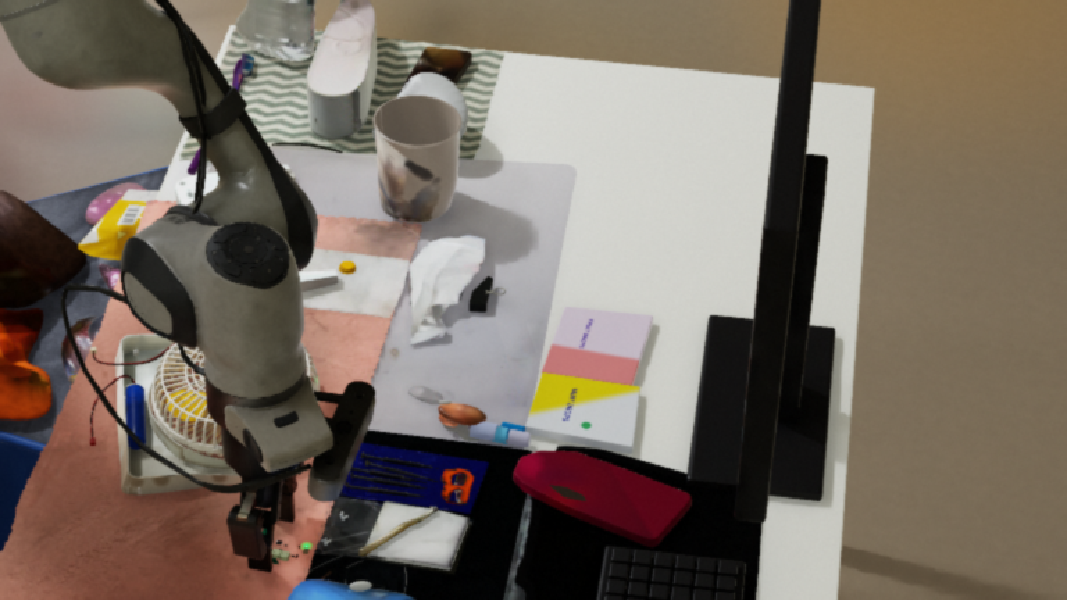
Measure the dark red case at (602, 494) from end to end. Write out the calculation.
Actual size ≈ 16.5 cm
Edges: (518, 462), (676, 523)
Size in the image = √((676 - 518)² + (523 - 462)²) = 169 px
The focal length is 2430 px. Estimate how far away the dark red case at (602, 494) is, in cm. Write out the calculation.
Depth = focal length · actual size / size in the image = 2430 · 16.5 / 169 = 237.2 cm
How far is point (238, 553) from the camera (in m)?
2.164
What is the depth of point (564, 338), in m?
2.449
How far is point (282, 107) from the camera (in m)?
2.747
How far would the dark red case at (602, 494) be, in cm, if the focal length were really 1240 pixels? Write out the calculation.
Depth = focal length · actual size / size in the image = 1240 · 16.5 / 169 = 121.1 cm
